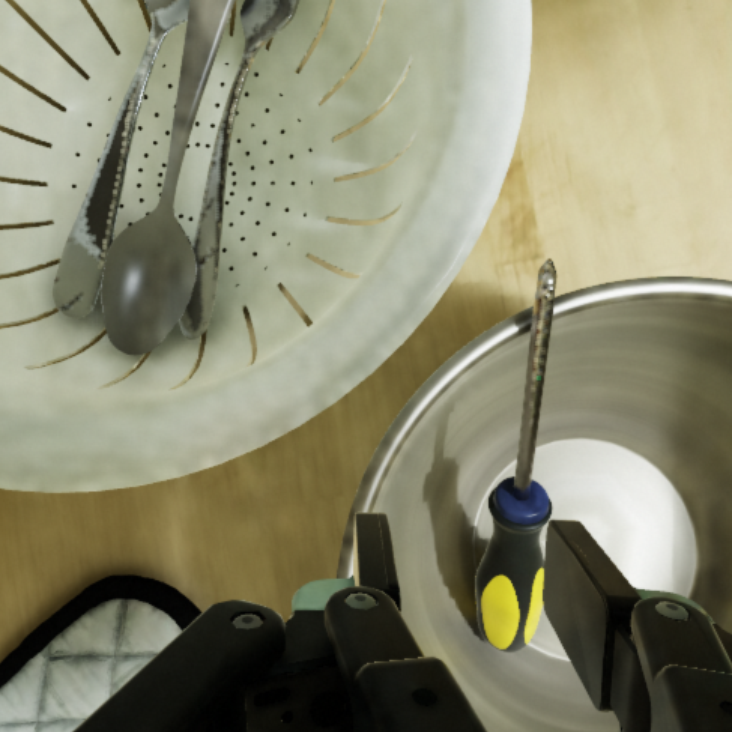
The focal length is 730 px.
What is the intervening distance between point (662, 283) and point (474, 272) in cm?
12.6

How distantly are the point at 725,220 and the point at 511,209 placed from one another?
0.328ft

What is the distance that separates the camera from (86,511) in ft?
1.169

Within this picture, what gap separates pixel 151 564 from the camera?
0.355m

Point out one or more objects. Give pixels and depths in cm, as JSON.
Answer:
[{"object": "metal spoons", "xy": [155, 305], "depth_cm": 32.0}, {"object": "cutlery", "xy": [71, 293], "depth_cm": 31.5}, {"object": "screwdriver", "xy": [495, 591], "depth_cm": 30.6}, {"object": "fork", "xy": [259, 20], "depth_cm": 29.0}]

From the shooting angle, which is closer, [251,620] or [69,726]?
[251,620]

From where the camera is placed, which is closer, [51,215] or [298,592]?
[298,592]

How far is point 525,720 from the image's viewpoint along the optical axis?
32.6 cm

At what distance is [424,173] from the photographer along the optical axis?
215 mm

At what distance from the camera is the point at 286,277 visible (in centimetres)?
33.7

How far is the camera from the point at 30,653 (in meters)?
0.338

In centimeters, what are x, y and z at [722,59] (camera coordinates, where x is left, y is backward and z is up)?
(-17.3, -35.9, 14.9)

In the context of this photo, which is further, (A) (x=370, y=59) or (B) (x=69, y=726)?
(B) (x=69, y=726)

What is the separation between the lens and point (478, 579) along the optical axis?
0.312m

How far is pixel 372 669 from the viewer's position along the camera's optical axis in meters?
0.096

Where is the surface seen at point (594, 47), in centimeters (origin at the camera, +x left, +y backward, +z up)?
(-11.3, -36.1, 15.8)

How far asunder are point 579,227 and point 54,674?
32.5 cm

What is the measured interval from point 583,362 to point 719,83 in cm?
16.2
